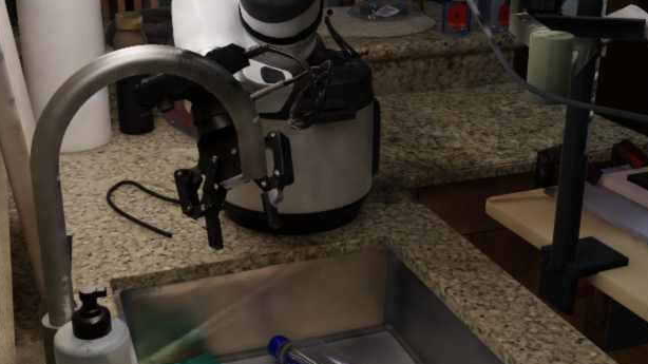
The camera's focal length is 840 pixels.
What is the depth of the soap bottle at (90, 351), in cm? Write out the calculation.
Actual size ≈ 5.7 cm
Opposite edges: (54, 354), (130, 348)
Size in the image = sqrt((130 - 54)^2 + (354 - 348)^2) = 76 px
Distance from the camera = focal length * actual size / size in the image = 840 * 5.7 / 76 = 63.0 cm
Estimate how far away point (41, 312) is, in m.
0.854
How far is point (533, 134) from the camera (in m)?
1.629
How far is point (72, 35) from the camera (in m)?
1.454
